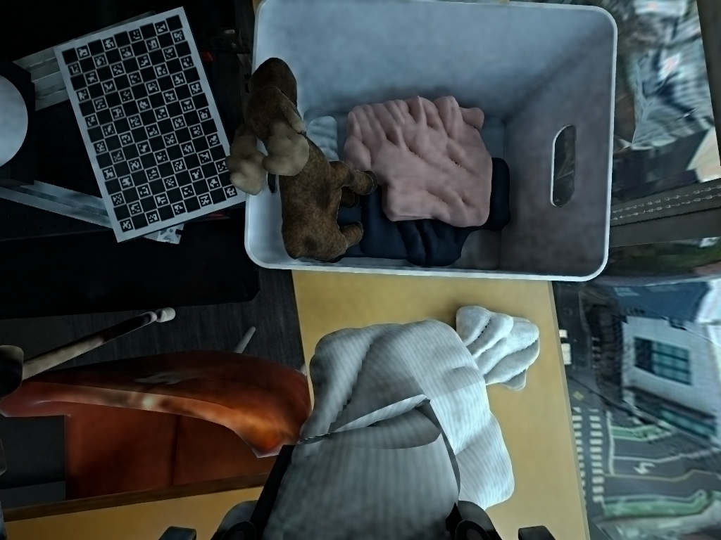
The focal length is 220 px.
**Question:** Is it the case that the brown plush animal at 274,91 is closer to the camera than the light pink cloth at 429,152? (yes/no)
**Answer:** Yes

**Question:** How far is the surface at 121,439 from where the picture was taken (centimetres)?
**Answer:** 58.3 centimetres

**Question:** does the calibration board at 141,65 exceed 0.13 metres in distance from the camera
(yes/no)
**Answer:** Yes

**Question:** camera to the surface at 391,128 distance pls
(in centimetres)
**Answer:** 30.8 centimetres

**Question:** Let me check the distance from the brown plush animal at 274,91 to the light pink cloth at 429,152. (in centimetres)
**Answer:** 21.4 centimetres

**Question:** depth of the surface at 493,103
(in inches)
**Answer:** 13.6 inches

